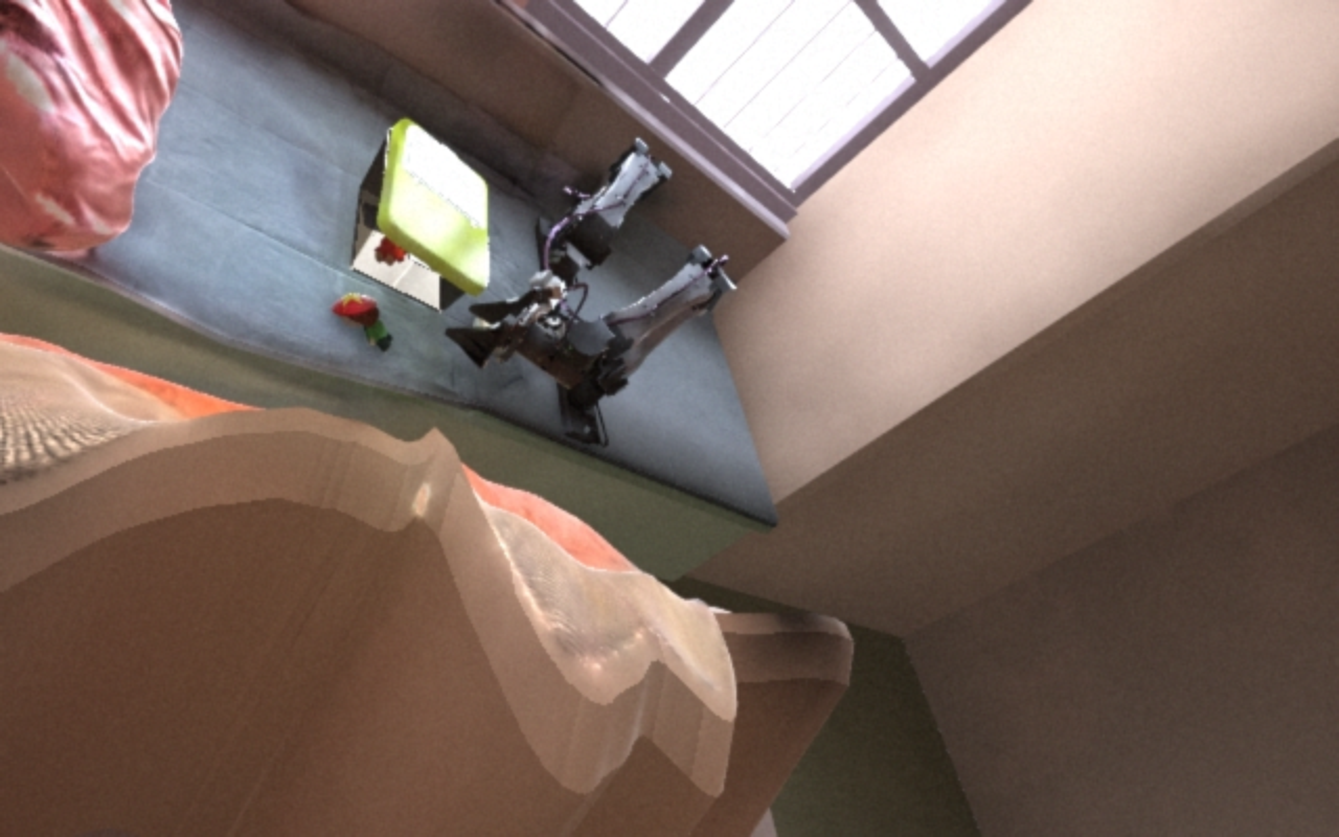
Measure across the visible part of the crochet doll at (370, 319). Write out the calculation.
Physical size ≈ 10.2 cm
Edges: (342, 297), (393, 338)
Apparent size = √((393 - 342)² + (338 - 297)²) = 65 px
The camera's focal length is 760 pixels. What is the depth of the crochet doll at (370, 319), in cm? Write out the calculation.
Depth = focal length × physical size / apparent size = 760 × 10.2 / 65 = 119.3 cm
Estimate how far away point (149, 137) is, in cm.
96.8
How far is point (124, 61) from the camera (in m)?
0.899
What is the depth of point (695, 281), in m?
1.266
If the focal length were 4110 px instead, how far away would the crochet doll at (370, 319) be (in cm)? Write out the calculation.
Depth = focal length × physical size / apparent size = 4110 × 10.2 / 65 = 645.0 cm
